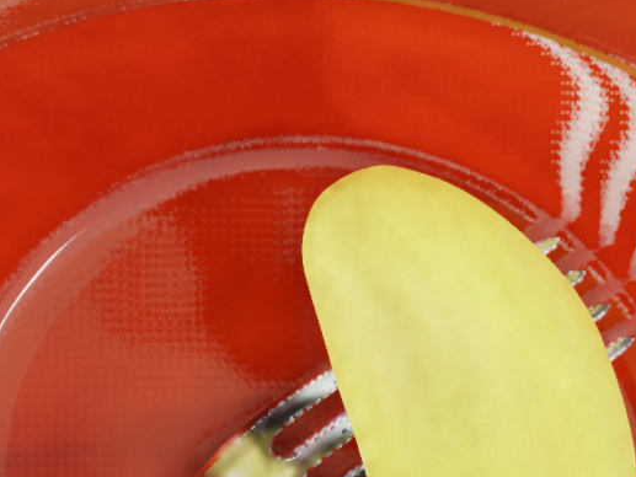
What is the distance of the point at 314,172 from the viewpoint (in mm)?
194

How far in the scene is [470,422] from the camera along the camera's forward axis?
146 mm

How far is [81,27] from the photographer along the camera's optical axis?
5.65 inches

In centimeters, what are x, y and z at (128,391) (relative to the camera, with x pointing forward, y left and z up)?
(20.2, 2.6, -2.1)

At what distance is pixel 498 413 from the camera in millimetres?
145

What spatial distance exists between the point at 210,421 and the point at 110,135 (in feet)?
0.146

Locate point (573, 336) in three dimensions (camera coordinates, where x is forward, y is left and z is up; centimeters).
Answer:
(15.0, -2.6, -1.0)

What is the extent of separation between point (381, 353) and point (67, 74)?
4.5cm

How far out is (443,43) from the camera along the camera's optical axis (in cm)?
15.2

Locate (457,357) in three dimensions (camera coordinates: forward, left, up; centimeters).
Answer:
(14.5, -1.4, -1.2)

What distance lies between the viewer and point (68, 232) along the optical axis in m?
0.196

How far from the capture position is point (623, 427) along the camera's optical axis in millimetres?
153

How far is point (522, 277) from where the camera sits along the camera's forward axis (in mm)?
150

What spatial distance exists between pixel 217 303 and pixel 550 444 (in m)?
0.064

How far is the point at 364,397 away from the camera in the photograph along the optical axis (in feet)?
0.495
